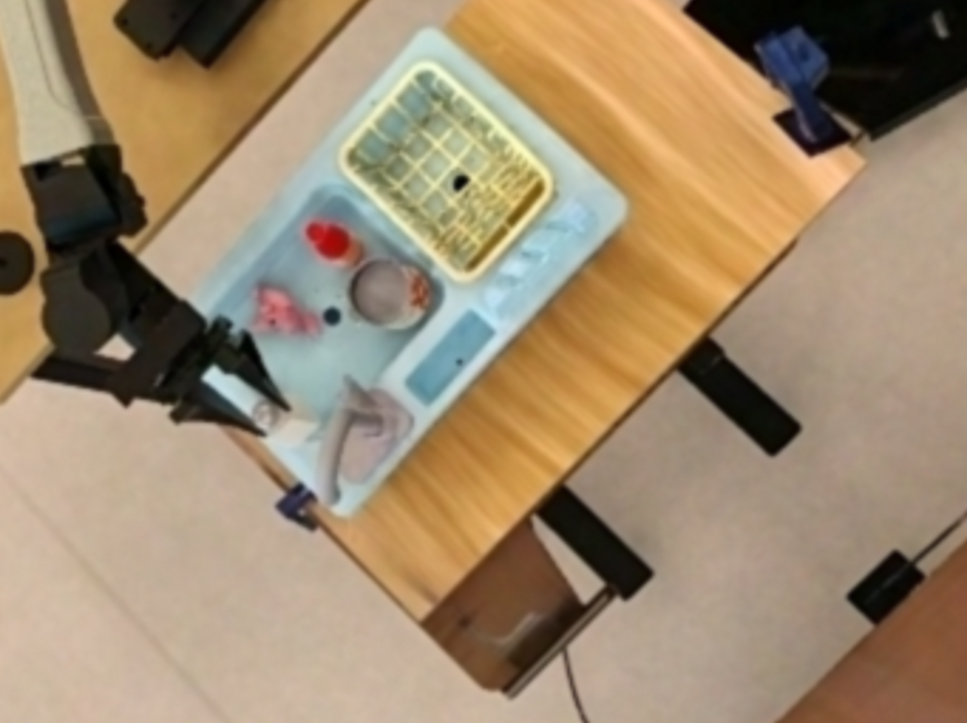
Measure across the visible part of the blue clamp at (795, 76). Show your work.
Actual size: about 11.5 cm
Edges: (780, 34), (823, 152)
Size in the image = sqrt((823 - 780)^2 + (152 - 34)^2) = 126 px
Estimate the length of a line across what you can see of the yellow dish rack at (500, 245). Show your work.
Actual size: about 13.0 cm
Edges: (397, 223), (498, 122)
Size in the image = sqrt((498 - 397)^2 + (223 - 122)^2) = 143 px
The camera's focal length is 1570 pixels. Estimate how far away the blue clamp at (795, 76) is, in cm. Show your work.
Distance from the camera = focal length * actual size / size in the image = 1570 * 11.5 / 126 = 143.3 cm
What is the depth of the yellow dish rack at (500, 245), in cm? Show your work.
Distance from the camera = focal length * actual size / size in the image = 1570 * 13.0 / 143 = 142.7 cm
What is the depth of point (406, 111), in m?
1.49
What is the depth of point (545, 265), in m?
1.42
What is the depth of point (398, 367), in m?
1.47
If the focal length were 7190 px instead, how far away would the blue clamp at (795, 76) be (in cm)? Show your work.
Distance from the camera = focal length * actual size / size in the image = 7190 * 11.5 / 126 = 656.2 cm
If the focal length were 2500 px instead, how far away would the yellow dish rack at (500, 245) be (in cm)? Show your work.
Distance from the camera = focal length * actual size / size in the image = 2500 * 13.0 / 143 = 227.3 cm
